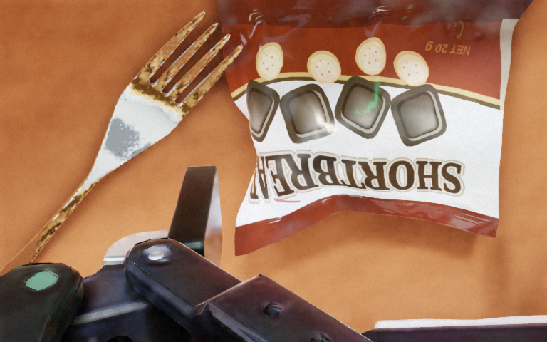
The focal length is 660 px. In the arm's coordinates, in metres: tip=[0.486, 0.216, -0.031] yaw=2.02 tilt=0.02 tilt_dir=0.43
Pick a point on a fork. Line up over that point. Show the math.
Fork: pixel (135, 115)
Where the gripper would land: (367, 124)
Error right in the image ≈ -0.078 m
Error up in the image ≈ -0.005 m
Image right, in the arm's axes = (cos(yaw), sin(yaw)) = (cos(2.02), sin(2.02)) = (-0.434, 0.901)
Image up, in the arm's axes = (-sin(yaw), cos(yaw)) = (-0.901, -0.434)
Move = error right * image right + error up * image up = -0.078 * (-0.434, 0.901) + (-0.005) * (-0.901, -0.434) = (0.038, -0.068) m
Goal = tip + move = (0.486, 0.216) + (0.038, -0.068) = (0.524, 0.148) m
Length of the move = sqrt(0.038^2 + (-0.068)^2) = 0.078 m
Already lined up (within 0.02 m)? 0.078 >= 0.02, so no
